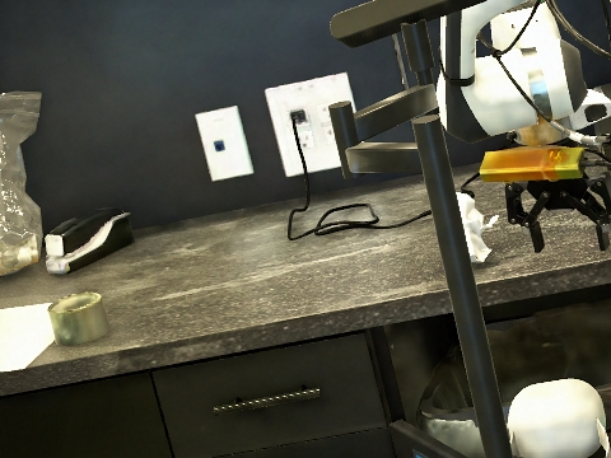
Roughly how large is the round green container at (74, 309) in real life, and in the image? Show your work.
Actual span ≈ 7.7 cm
Opposite edges: (51, 325), (105, 311)
Span in the image = sqrt((105 - 51)^2 + (325 - 311)^2) = 56 px
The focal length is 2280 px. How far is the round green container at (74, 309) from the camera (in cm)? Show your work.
Distance = focal length * actual span / span in the image = 2280 * 7.7 / 56 = 313.5 cm
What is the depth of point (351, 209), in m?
3.559
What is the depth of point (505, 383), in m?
3.536
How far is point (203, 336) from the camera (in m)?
3.111
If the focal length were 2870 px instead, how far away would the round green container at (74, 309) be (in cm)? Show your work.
Distance = focal length * actual span / span in the image = 2870 * 7.7 / 56 = 394.6 cm
